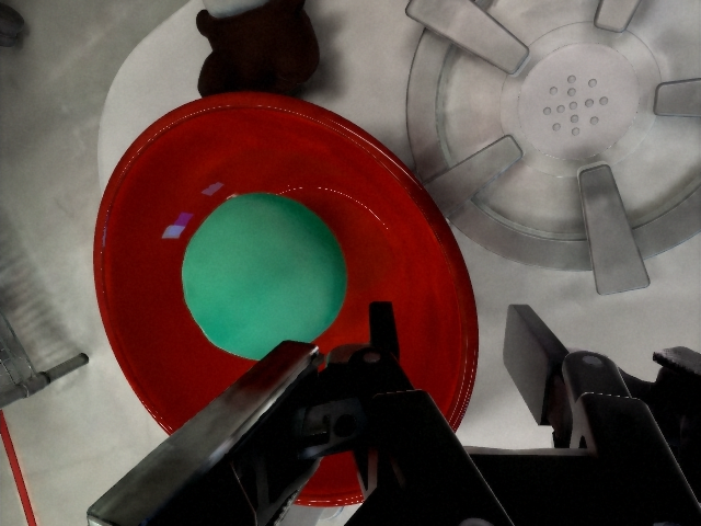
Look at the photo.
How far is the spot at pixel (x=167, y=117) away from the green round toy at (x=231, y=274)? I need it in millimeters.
Approximately 59 millimeters.
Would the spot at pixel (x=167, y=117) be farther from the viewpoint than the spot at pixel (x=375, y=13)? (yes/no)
No.
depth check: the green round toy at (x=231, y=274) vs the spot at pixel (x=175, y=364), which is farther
The spot at pixel (x=175, y=364).
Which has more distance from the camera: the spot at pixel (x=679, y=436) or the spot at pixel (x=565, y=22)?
The spot at pixel (x=565, y=22).
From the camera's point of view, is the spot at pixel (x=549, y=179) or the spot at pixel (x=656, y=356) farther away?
The spot at pixel (x=549, y=179).
